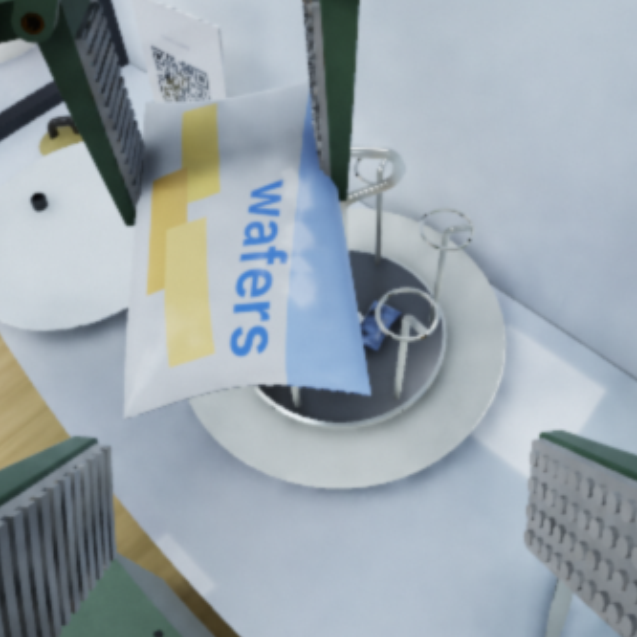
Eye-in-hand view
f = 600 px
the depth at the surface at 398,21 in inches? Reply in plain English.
Close to 16 inches.
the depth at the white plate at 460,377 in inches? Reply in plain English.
Close to 19 inches.
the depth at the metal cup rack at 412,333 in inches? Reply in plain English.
Close to 19 inches.
